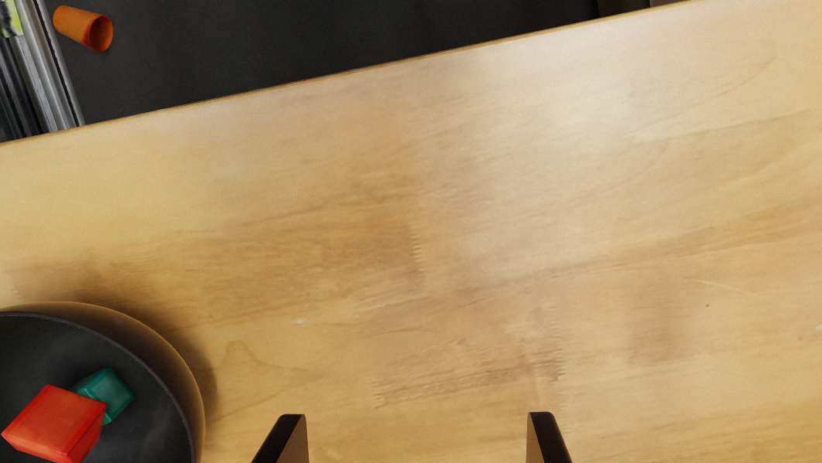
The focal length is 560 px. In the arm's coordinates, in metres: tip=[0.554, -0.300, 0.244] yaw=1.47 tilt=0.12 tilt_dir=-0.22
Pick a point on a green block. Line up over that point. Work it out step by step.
Green block: at (106, 390)
Where the gripper would land: (437, 225)
Offset right in the image ≈ -0.219 m
Offset up in the image ≈ -0.108 m
Image right, in the arm's axes = (cos(yaw), sin(yaw)) = (cos(1.47), sin(1.47)) = (0.101, 0.995)
Image up, in the arm's axes = (-sin(yaw), cos(yaw)) = (-0.995, 0.101)
Move = offset right × image right + offset up × image up = -0.219 × (0.101, 0.995) + (-0.108) × (-0.995, 0.101) = (0.085, -0.229) m
New position = tip + move = (0.554, -0.300) + (0.085, -0.229) = (0.639, -0.529) m
Length of the move = √(0.085² + (-0.229)²) = 0.244 m
Lined up before moving (within 0.02 m)? 0.244 ≥ 0.02, so no
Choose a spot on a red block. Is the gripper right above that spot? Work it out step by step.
Red block: at (55, 429)
Where the gripper would land: (437, 225)
Offset right in the image ≈ -0.228 m
Offset up in the image ≈ -0.110 m
Image right, in the arm's axes = (cos(yaw), sin(yaw)) = (cos(1.47), sin(1.47)) = (0.101, 0.995)
Image up, in the arm's axes = (-sin(yaw), cos(yaw)) = (-0.995, 0.101)
Move = offset right × image right + offset up × image up = -0.228 × (0.101, 0.995) + (-0.110) × (-0.995, 0.101) = (0.086, -0.238) m
New position = tip + move = (0.554, -0.300) + (0.086, -0.238) = (0.640, -0.538) m
Length of the move = √(0.086² + (-0.238)²) = 0.253 m
Lined up (within 0.02 m)? 0.253 ≥ 0.02, so no
